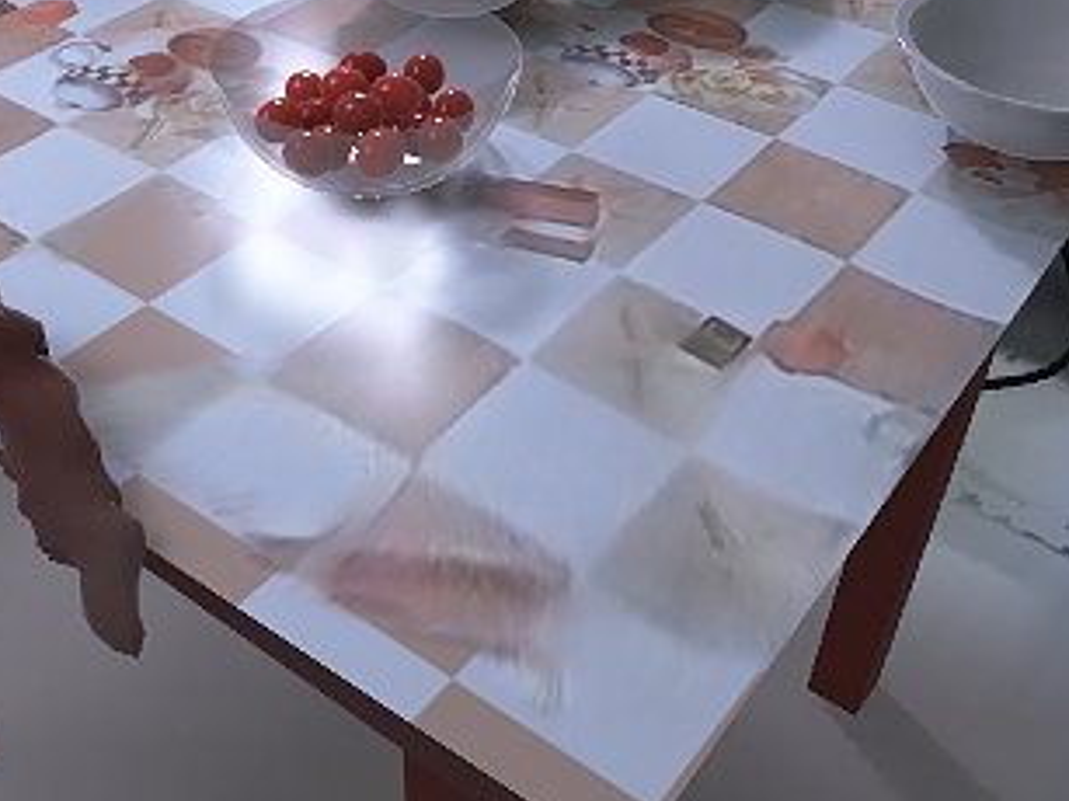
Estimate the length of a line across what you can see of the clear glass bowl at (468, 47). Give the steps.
Actual span: about 12.8 cm
Edges: (216, 92), (515, 92)
Span in the image = 515 - 216 = 299 px
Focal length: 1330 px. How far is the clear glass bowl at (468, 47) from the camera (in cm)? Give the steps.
Depth = focal length * actual span / span in the image = 1330 * 12.8 / 299 = 56.9 cm
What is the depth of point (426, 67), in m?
0.598
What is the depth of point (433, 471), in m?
0.450
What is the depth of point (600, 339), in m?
0.503
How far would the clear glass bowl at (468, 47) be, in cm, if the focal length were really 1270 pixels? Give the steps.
Depth = focal length * actual span / span in the image = 1270 * 12.8 / 299 = 54.4 cm
